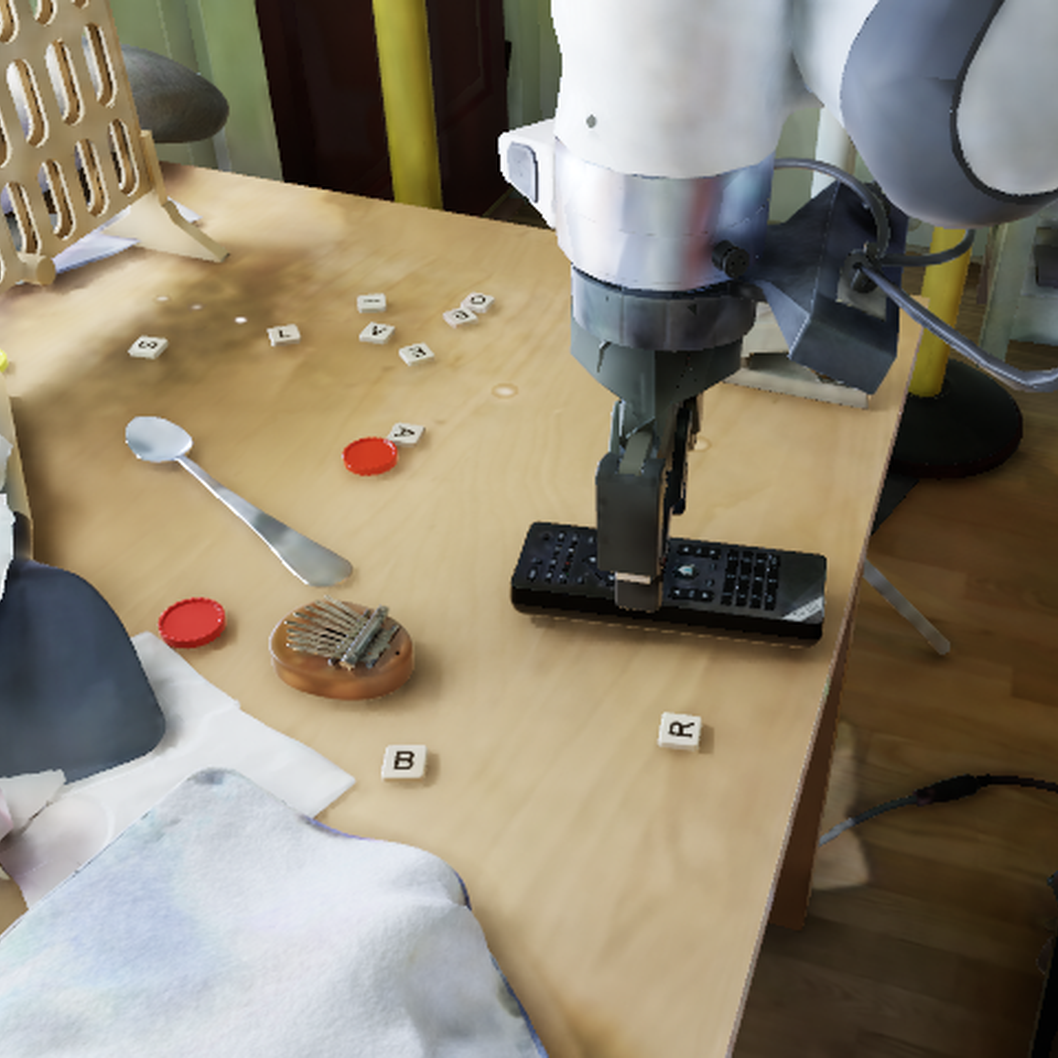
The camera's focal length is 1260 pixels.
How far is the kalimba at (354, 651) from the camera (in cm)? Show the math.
Physical size ≈ 7.0 cm
Edge pixels: (270, 637), (414, 662)
Size in pixels = √((414 − 270)² + (662 − 637)²) = 146 px
Depth = focal length × physical size / size in pixels = 1260 × 7.0 / 146 = 60.4 cm
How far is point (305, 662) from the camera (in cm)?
60.0
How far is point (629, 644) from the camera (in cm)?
64.4
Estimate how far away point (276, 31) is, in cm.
171.5
